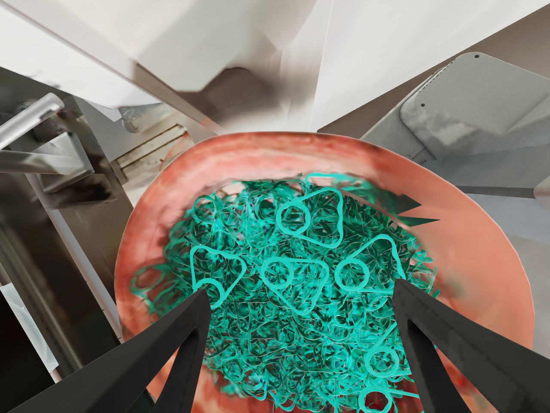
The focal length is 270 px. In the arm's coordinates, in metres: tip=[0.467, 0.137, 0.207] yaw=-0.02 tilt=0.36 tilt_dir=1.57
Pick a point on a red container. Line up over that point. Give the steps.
Red container: at (490, 297)
Where the gripper would land: (298, 230)
Gap right in the image ≈ 0.152 m
Gap up in the image ≈ -0.056 m
Image right, in the arm's axes = (cos(yaw), sin(yaw)) = (cos(-0.02), sin(-0.02)) = (1.000, -0.020)
Image up, in the arm's axes = (-sin(yaw), cos(yaw)) = (0.020, 1.000)
Move = gap right × image right + gap up × image up = 0.152 × (1.000, -0.020) + (-0.056) × (0.020, 1.000) = (0.151, -0.059) m
New position = tip + move = (0.467, 0.137) + (0.151, -0.059) = (0.618, 0.078) m
Distance to move = √(0.151² + (-0.059)²) = 0.162 m
Lined up to begin with (within 0.02 m)? 0.162 ≥ 0.02, so no
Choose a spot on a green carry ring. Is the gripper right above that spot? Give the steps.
Green carry ring: at (307, 211)
Where the gripper would land: (298, 230)
Gap right in the image ≈ 0.009 m
Gap up in the image ≈ 0.018 m
Image right, in the arm's axes = (cos(yaw), sin(yaw)) = (cos(-0.02), sin(-0.02)) = (1.000, -0.020)
Image up, in the arm's axes = (-sin(yaw), cos(yaw)) = (0.020, 1.000)
Move = gap right × image right + gap up × image up = 0.009 × (1.000, -0.020) + 0.018 × (0.020, 1.000) = (0.009, 0.018) m
New position = tip + move = (0.467, 0.137) + (0.009, 0.018) = (0.476, 0.155) m
Distance to move = √(0.009² + 0.018²) = 0.02012 m
Lined up (within 0.02 m)? 0.02012 ≥ 0.02, so no
